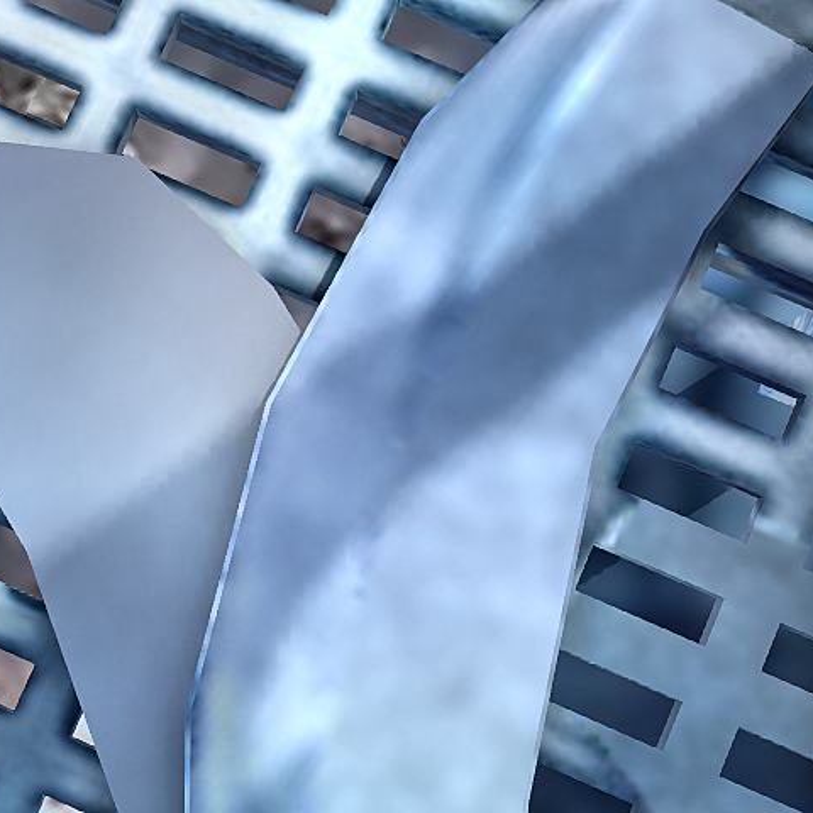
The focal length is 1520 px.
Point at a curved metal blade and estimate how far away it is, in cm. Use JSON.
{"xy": [436, 536], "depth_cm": 26.2}
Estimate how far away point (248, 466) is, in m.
0.267
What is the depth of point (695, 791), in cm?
26.7
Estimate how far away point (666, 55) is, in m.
0.272
